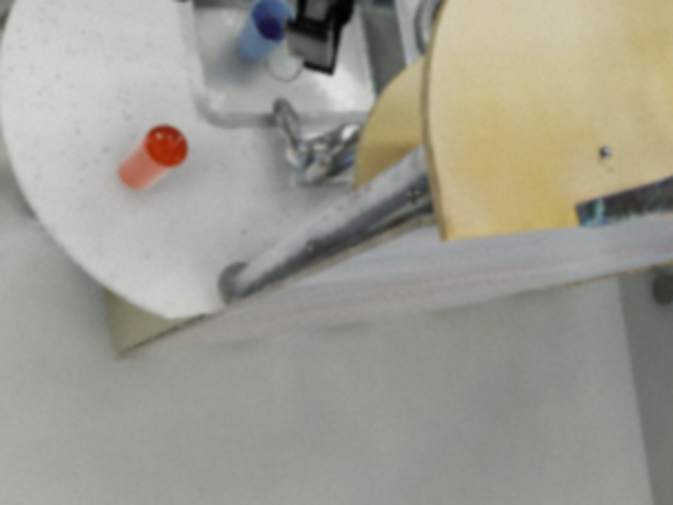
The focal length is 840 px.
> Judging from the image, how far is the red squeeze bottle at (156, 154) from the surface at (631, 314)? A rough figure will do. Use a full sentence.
The distance separating the red squeeze bottle at (156, 154) and the surface at (631, 314) is roughly 1.3 metres.
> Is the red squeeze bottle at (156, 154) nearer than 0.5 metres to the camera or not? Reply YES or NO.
NO
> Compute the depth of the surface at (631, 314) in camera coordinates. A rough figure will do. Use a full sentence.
Relative to the camera, the surface at (631, 314) sits at a depth of 1.7 metres.
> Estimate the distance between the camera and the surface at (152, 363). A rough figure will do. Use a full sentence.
The camera is separated from the surface at (152, 363) by 1.3 metres.
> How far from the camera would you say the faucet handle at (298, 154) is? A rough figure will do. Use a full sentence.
The faucet handle at (298, 154) is at a depth of 0.8 metres.
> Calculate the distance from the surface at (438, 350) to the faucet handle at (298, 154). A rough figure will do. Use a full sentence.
The distance of the surface at (438, 350) from the faucet handle at (298, 154) is about 0.8 metres.
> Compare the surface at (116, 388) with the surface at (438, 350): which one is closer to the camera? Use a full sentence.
Comparing the surface at (116, 388) and the surface at (438, 350), the smaller distance from the camera belongs to the surface at (116, 388).
